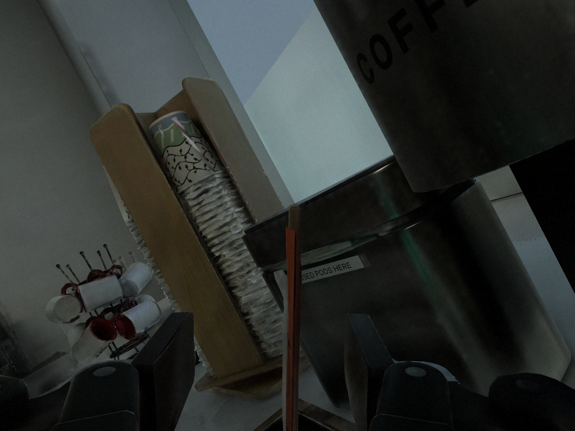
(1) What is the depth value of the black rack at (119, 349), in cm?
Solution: 149.3 centimeters
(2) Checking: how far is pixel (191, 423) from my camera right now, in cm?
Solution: 64.1 centimeters
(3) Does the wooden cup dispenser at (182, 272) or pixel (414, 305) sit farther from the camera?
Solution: The wooden cup dispenser at (182, 272)
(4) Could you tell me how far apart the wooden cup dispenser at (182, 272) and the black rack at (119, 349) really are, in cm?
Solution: 103.8 centimeters
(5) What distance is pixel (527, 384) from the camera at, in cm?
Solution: 7.6 centimeters
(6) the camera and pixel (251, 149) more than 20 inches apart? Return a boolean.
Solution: True
